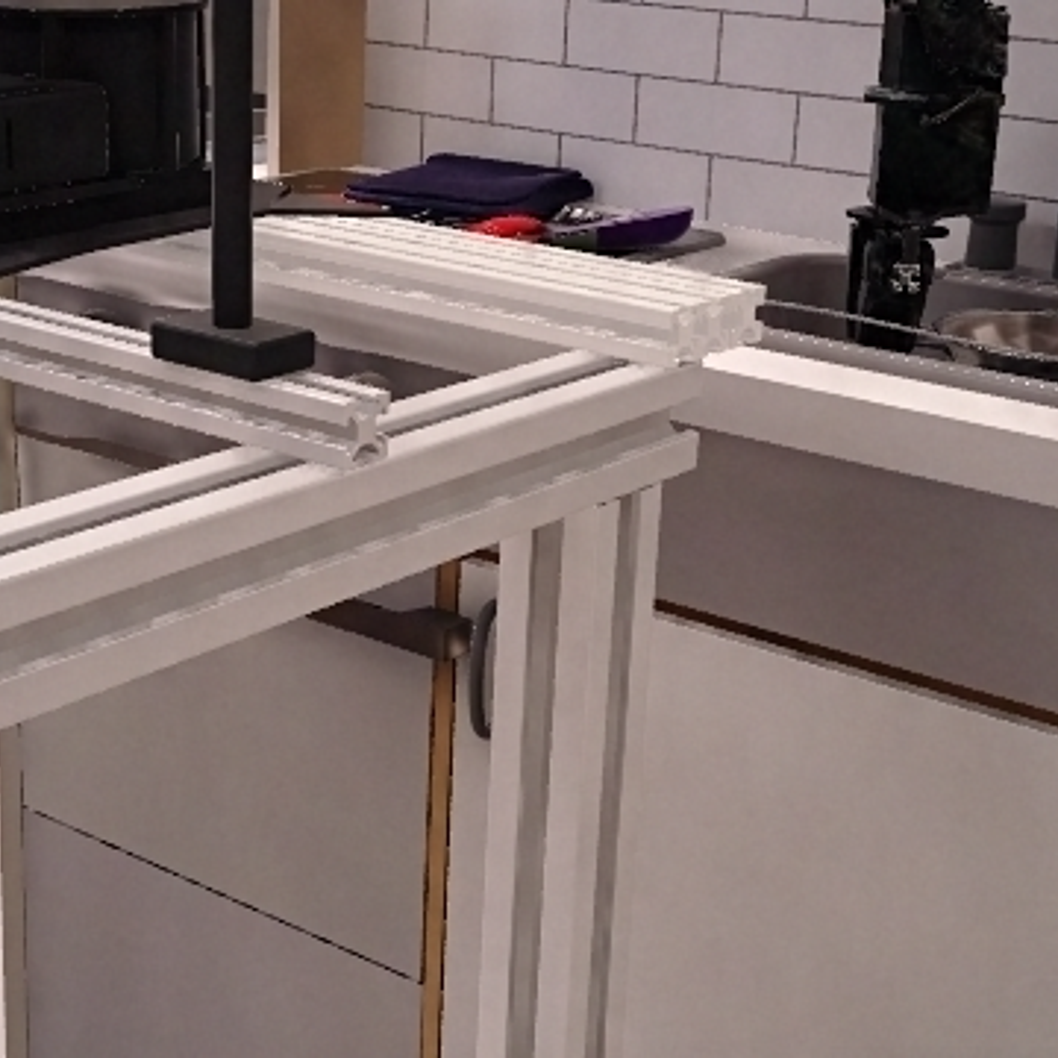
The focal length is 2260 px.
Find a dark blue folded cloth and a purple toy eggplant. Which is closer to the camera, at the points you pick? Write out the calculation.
Dark blue folded cloth: pixel (448, 177), depth ≈ 123.8 cm
Purple toy eggplant: pixel (592, 239), depth ≈ 109.0 cm
Depths: 109.0 < 123.8
Closer: purple toy eggplant
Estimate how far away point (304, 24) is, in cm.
128.8
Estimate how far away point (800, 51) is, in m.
1.15
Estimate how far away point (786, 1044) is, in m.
0.96
